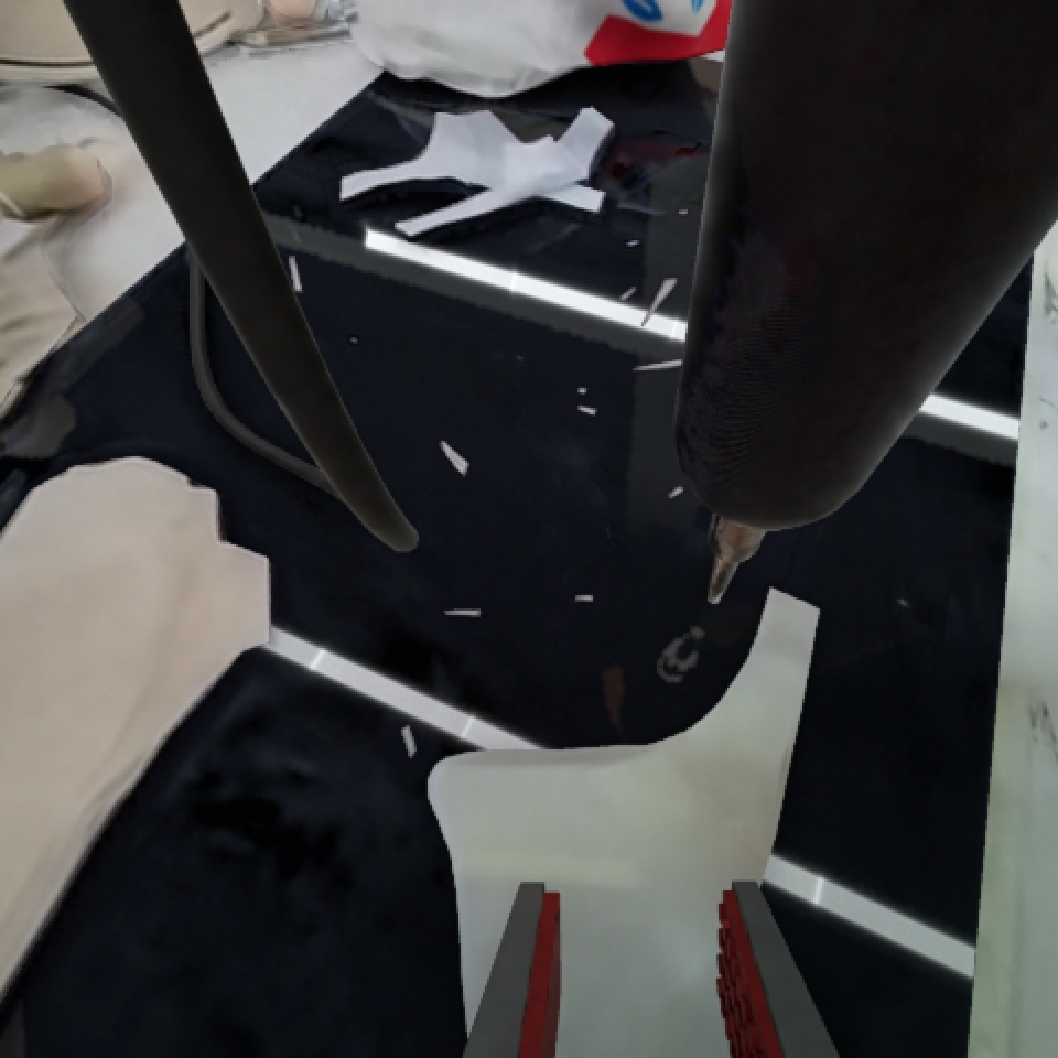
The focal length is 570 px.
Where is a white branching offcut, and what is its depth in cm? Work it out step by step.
Pixel: (510, 181)
Edge pixels: (341, 190), (605, 151)
Size in pixels = sqrt((605 - 341)^2 + (190 - 151)^2) = 267 px
Physical size ≈ 14.7 cm
Distance = focal length * physical size / size in pixels = 570 * 14.7 / 267 = 31.4 cm
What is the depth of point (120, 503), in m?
0.21
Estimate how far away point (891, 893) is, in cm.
16.6
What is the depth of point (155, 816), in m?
0.17
